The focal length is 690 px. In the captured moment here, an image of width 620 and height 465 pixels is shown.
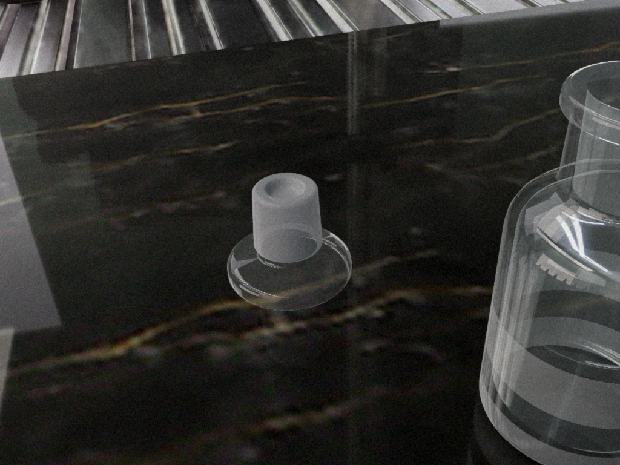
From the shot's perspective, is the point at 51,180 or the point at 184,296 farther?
the point at 51,180

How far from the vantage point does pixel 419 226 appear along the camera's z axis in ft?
0.765

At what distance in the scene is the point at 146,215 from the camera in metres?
0.244

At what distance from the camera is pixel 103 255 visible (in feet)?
0.738

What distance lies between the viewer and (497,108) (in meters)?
0.307

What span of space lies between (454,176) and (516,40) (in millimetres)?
156

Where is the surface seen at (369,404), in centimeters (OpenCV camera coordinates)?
(1.5, 4.3, 17.0)

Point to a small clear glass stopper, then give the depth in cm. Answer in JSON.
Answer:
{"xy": [289, 215], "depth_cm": 19.0}

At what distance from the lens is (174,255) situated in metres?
0.224

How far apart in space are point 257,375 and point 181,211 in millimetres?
86

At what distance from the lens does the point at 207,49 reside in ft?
1.366

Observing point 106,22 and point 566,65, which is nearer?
point 566,65

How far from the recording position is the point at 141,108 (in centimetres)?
31.9

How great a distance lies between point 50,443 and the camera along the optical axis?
16.4cm

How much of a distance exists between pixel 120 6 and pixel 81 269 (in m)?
0.290

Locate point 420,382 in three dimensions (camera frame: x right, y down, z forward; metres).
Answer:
(0.028, 0.038, 0.176)

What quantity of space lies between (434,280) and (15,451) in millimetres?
123
